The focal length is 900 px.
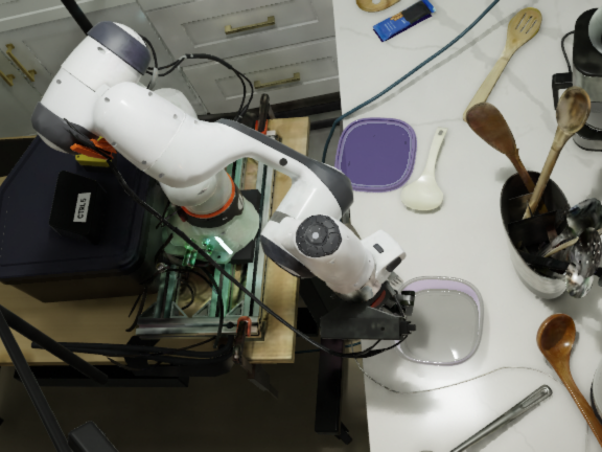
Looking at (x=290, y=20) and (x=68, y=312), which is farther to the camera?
(x=290, y=20)

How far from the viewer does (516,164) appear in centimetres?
157.1

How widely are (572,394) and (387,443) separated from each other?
32.7cm

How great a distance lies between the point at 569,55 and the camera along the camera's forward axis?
181.8cm

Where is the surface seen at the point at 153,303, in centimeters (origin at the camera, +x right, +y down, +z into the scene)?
(-32.4, 17.1, 197.5)

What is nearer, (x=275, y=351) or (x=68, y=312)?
(x=275, y=351)

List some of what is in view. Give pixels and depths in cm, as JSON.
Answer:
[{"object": "small black box", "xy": [77, 222], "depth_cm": 185.3}, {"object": "wooden utensil", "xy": [490, 118], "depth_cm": 154.1}, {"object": "purple container lid", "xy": [359, 155], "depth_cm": 183.4}]

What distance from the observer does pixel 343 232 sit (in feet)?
4.40

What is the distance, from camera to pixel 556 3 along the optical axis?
1.88 meters

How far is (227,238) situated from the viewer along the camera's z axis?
75.29 inches

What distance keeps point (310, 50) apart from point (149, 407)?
1174 mm

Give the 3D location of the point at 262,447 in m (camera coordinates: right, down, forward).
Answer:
(-0.109, 0.631, 2.568)

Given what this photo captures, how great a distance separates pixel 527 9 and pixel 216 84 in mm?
1198

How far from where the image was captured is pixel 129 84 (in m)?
1.32

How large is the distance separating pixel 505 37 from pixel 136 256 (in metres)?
0.89

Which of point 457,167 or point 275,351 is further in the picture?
point 275,351

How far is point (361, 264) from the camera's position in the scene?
54.54 inches

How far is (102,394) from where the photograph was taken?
2765 mm
